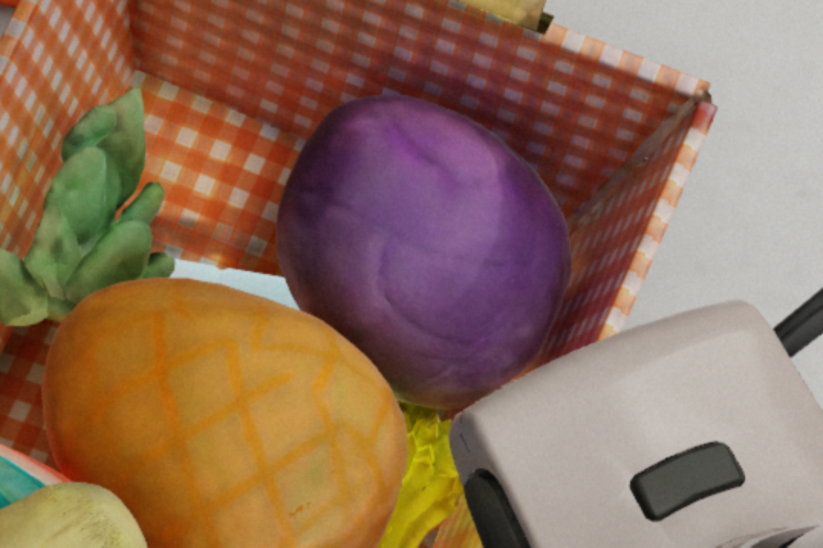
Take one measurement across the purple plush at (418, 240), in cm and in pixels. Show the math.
True span ~ 8.5 cm
Endpoints: (309, 138), (538, 352)
Apparent span = sqrt((538 - 309)**2 + (352 - 138)**2) = 313 px
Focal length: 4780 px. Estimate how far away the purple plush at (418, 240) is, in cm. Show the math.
Distance from the camera = focal length * true span / apparent span = 4780 * 8.5 / 313 = 129.8 cm
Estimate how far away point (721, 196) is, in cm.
135.8
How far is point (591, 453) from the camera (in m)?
0.880
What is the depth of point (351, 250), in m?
1.272
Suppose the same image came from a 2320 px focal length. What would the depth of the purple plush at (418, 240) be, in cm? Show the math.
Distance from the camera = focal length * true span / apparent span = 2320 * 8.5 / 313 = 63.0 cm
